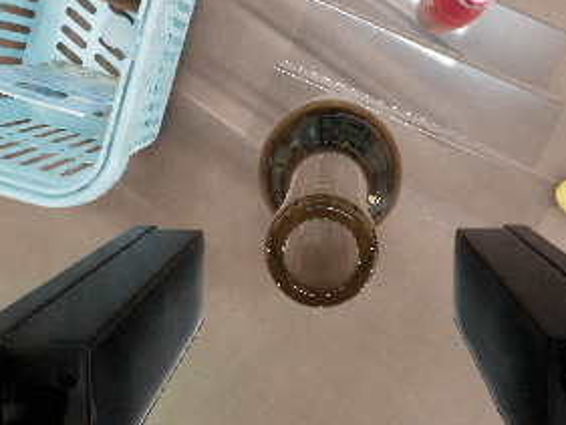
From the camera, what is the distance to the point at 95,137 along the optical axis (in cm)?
59.5

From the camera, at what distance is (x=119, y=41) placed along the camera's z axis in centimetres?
57.4

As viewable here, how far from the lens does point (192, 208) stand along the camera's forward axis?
2.043ft

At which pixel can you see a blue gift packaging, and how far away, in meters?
(39, 87), 0.529 meters

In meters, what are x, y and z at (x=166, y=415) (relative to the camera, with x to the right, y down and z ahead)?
(-0.136, 0.242, 0.697)

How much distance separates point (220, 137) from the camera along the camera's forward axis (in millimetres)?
595

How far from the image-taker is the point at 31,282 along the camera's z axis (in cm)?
67.2

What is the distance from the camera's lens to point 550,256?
78 mm

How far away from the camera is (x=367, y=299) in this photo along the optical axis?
625 millimetres

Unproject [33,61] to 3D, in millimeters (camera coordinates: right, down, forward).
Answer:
(-292, -191, 592)

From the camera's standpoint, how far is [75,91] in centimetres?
49.1
